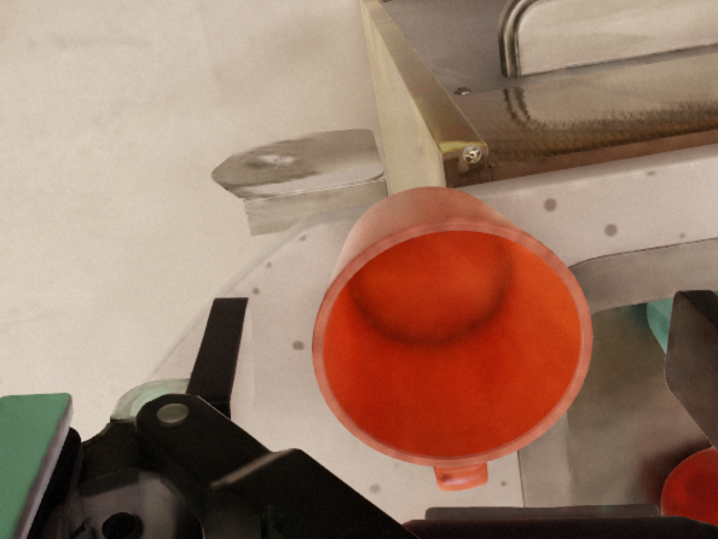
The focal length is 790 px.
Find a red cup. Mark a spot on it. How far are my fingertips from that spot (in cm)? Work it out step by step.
Where the fingertips would meet: pixel (450, 301), depth ≈ 17.1 cm
Red cup: pixel (462, 353), depth ≈ 20.1 cm
Ahead = object depth - fingertip depth = 20.1 - 17.1 = 3.0 cm
Right of the fingertips ≈ 0.8 cm
Down from the fingertips ≈ 1.8 cm
Total distance = sqrt(ahead^2 + right^2 + down^2) = sqrt(3.0^2 + 0.8^2 + 1.8^2) = 3.6 cm
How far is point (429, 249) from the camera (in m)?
0.198
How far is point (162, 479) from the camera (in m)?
0.108
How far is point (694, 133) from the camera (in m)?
0.202
